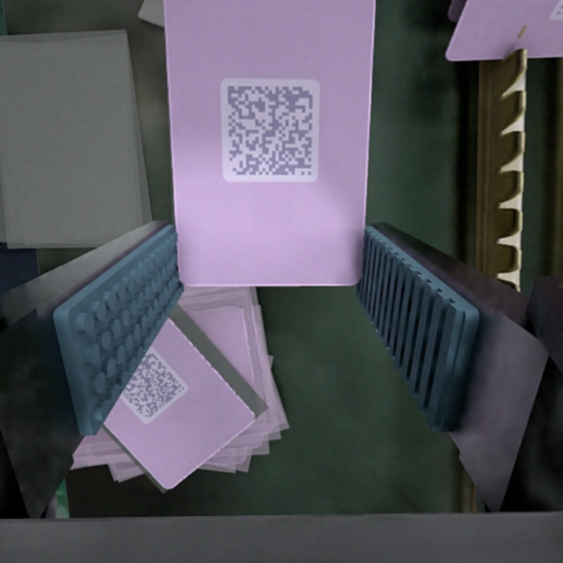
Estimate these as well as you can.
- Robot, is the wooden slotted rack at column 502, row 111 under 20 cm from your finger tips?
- Yes
